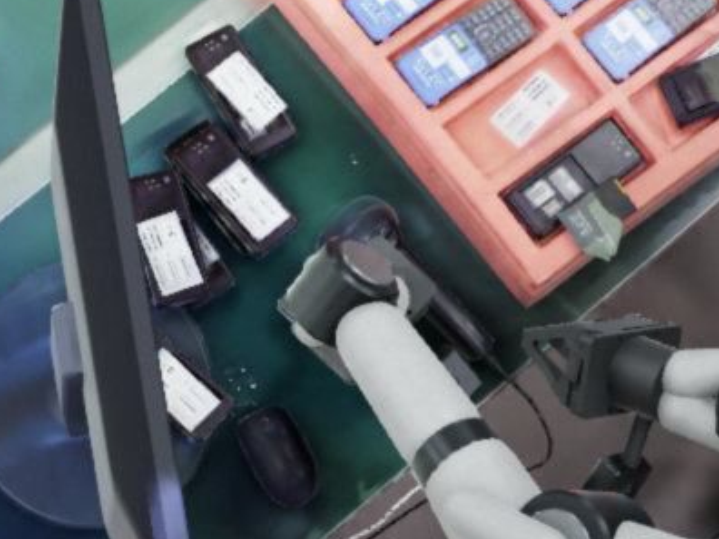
Comparing point (616,509) and the black phone located at (610,158), the more distant object is the black phone located at (610,158).
Straight-line distance, point (385,323) to the black phone located at (610,158): 1.2ft.
Between point (138,382) and the black mouse located at (296,483), the one that comes first in depth is point (138,382).
Along the camera's viewing axis, point (251,383) is 7.7ft out.
From where the picture was taken, point (46,131) is about 7.9ft away.
In this photo, of point (385,323) and point (460,40), the more distant one is point (460,40).
The depth of the monitor located at (91,405) is 7.0ft.
